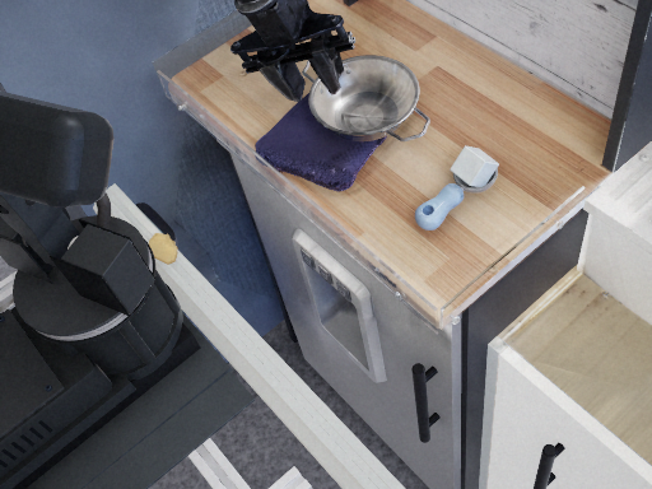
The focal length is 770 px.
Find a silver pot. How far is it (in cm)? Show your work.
Location: (363, 98)
Edges: (308, 98), (418, 98)
Apparent span = 418 - 308 = 110 px
Physical span ≈ 9.7 cm
Depth = focal length · physical span / apparent span = 770 · 9.7 / 110 = 67.9 cm
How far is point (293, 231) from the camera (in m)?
0.800
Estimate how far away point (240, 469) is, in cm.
116.4
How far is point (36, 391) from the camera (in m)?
0.512
